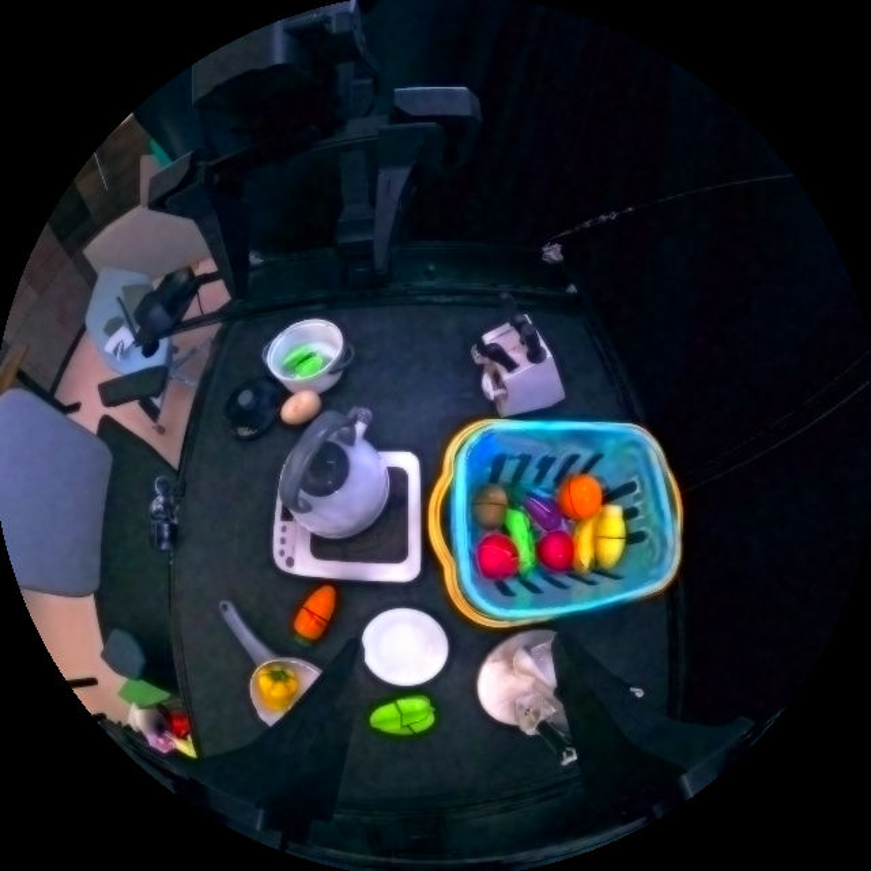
How far is the purple toy eggplant beyond where the jaws currently end, along the gripper axis? Answer: approx. 25.2 centimeters
From the end effector's own viewpoint, up or down to point at the white round plate located at (x=403, y=658)? Answer: down
Would you say the white pot located at (x=331, y=365) is less than 79 centimeters from the gripper's fingertips? Answer: yep
How far must you still advance to be level with the white round plate located at (x=403, y=658)? Answer: approx. 13.5 centimeters
Figure out the three-component gripper-frame offset to the black pot lid located at (x=240, y=421). Answer: 30.2 centimeters to the left, then 0.4 centimeters up, then 31.8 centimeters forward
Determine whether the gripper is lined up with the toy kettle located at (x=358, y=506) to a tolerance of 5 centimeters. Answer: nope
need to line up on the surface at (x=330, y=413), how much each way Answer: 10.3 centimeters to the left, then 4.3 centimeters up
